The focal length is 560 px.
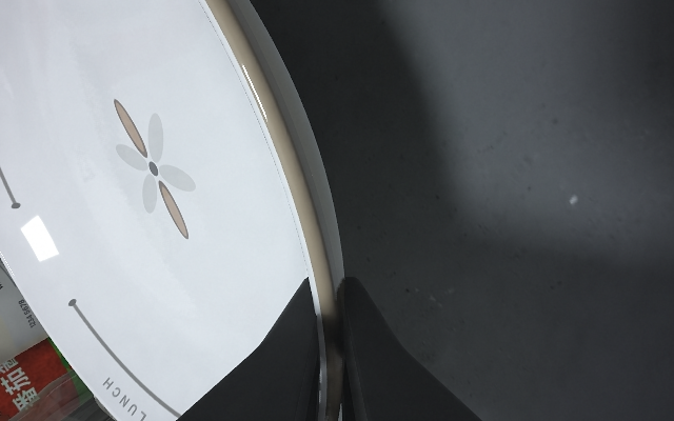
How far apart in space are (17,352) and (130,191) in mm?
152

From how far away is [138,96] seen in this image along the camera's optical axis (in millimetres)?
160

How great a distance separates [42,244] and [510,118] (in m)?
0.188

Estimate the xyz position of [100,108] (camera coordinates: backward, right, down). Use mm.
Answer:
(-179, -76, -32)

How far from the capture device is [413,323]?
181 millimetres

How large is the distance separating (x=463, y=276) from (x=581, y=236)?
0.037m

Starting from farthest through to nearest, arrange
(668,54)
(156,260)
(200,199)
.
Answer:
(156,260) > (200,199) > (668,54)

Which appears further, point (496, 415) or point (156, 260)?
point (156, 260)

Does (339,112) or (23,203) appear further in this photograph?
(23,203)

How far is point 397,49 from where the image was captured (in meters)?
0.141

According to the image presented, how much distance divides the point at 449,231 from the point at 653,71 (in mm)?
65

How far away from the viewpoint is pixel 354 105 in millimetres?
158

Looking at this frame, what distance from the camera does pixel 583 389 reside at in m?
0.148

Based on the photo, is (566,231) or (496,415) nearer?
(566,231)

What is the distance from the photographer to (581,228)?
12.9 cm

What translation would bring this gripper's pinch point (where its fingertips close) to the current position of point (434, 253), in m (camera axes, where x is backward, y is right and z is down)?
(-0.043, 0.029, -0.007)

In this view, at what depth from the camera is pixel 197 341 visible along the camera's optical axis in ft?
0.646

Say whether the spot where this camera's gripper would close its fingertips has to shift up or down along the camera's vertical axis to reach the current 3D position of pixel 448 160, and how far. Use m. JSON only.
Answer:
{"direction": "up", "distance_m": 0.032}

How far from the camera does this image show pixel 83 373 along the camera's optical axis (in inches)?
8.50

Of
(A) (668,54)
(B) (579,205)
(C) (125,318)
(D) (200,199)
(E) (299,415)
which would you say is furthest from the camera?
(C) (125,318)

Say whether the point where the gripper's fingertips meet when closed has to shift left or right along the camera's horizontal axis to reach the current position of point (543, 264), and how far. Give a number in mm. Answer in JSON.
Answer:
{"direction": "right", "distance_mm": 53}

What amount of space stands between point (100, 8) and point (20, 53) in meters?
0.058

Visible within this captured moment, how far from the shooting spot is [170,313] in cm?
20.5

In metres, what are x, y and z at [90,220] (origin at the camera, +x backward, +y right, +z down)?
(-0.218, -0.096, 0.004)

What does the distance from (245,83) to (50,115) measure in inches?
6.03

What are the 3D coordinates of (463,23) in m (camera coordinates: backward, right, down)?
(-0.127, 0.029, -0.042)

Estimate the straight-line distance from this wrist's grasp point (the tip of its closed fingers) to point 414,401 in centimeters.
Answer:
5.3
